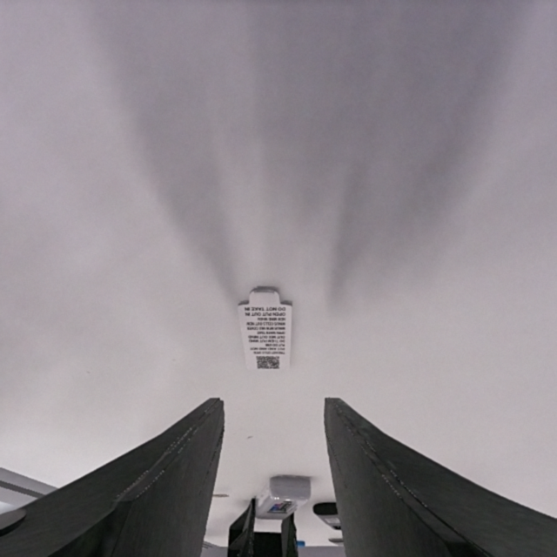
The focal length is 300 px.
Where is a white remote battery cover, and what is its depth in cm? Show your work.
Location: (273, 325)
Endpoints: (241, 328), (291, 328)
Size in the image = 291 - 241 = 50 px
Actual size ~ 2.4 cm
Distance = focal length * actual size / size in the image = 300 * 2.4 / 50 = 14.4 cm
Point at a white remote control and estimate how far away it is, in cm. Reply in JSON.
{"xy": [277, 484], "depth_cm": 31.9}
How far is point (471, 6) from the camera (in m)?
0.065
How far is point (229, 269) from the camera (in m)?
0.119
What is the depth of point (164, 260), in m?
0.116
